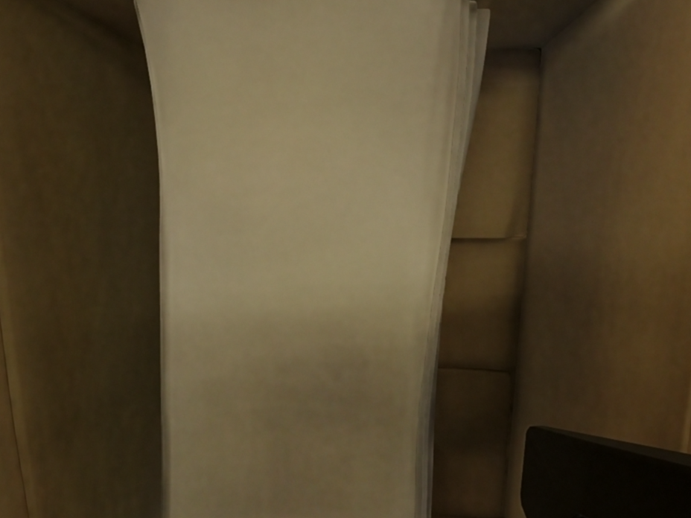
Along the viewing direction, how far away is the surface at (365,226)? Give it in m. The distance from the camera to the surface at (365,226) is 0.136 m.
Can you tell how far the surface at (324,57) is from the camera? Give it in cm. The surface at (324,57) appears at a camera distance of 12.2 cm.
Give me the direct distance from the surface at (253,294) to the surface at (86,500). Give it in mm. The segment joining the surface at (253,294) and the surface at (86,500) has a length of 87 mm.
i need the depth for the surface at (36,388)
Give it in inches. The camera is separated from the surface at (36,388) by 4.9 in.
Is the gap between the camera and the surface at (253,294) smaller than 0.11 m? No
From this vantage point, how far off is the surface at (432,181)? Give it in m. Seen from the camera, the surface at (432,181) lies at a depth of 0.133 m.
